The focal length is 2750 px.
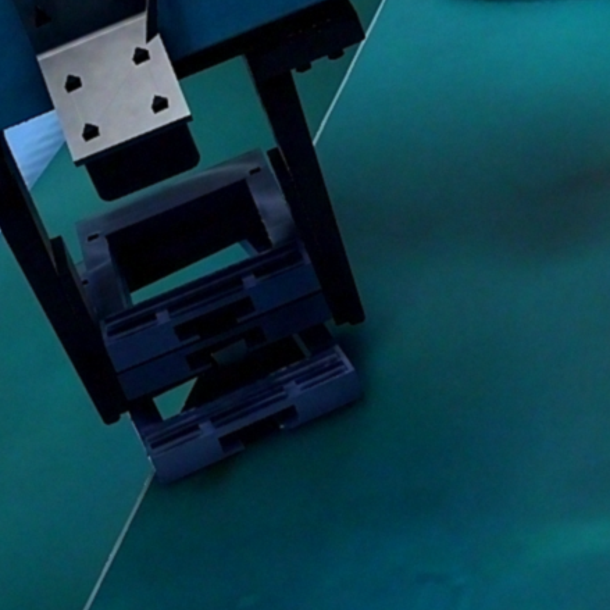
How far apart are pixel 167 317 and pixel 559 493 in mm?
113

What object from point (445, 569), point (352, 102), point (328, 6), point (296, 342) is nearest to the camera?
point (445, 569)

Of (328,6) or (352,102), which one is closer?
(328,6)

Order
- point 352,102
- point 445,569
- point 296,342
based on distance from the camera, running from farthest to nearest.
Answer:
point 352,102 > point 296,342 > point 445,569

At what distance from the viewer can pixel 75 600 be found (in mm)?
2218

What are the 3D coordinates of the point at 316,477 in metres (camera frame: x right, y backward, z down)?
(0.003, -0.624, 0.039)

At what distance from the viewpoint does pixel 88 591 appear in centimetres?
222.5

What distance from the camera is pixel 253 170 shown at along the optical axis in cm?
70.5

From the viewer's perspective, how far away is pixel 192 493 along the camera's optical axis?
63.7cm

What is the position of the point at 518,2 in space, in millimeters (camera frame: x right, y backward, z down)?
(65, -833, -92)

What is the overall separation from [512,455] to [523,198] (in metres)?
0.13

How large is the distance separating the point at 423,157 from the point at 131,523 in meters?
0.17

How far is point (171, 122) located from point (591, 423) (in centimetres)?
11.3

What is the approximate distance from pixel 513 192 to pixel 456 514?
0.495ft

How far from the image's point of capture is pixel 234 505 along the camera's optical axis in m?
0.63

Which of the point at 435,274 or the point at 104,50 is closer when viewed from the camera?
the point at 104,50

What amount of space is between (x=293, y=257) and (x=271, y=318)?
1.6 cm

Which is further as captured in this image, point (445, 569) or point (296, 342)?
point (296, 342)

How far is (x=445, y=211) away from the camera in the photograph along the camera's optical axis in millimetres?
723

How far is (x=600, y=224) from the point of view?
0.69 meters

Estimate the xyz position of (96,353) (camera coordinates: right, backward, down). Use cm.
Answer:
(-5.0, -65.4, 1.2)

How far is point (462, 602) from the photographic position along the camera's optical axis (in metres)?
0.56

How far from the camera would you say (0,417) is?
100.68 inches
